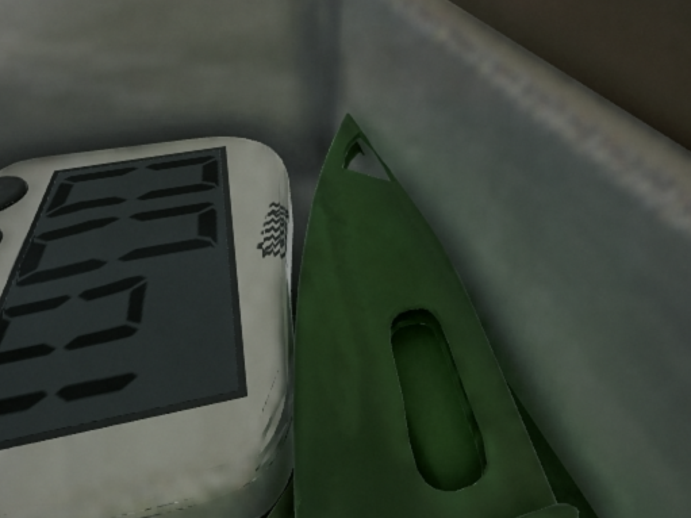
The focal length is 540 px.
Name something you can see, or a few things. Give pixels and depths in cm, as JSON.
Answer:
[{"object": "green utensil", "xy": [398, 336], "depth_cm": 7.6}]

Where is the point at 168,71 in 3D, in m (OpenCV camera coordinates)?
(-0.037, -0.039, 0.114)

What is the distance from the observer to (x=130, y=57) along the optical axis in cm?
11.1

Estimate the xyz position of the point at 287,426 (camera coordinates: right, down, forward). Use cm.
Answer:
(-0.7, 2.0, 6.4)

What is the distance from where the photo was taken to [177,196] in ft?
0.326

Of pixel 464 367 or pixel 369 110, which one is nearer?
pixel 464 367

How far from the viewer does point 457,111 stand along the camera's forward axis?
0.072m

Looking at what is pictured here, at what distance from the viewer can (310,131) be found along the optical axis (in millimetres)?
130

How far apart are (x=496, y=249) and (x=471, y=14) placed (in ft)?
0.123

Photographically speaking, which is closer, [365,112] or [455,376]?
[455,376]

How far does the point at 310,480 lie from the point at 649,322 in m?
0.036

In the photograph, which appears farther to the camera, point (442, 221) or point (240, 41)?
point (240, 41)

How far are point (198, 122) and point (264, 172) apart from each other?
0.027 m

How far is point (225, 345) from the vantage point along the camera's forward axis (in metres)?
0.070

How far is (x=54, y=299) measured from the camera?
0.259 feet

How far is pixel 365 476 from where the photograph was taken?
5.5 cm

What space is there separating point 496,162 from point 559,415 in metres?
0.030

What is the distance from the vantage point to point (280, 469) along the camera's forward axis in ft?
0.208
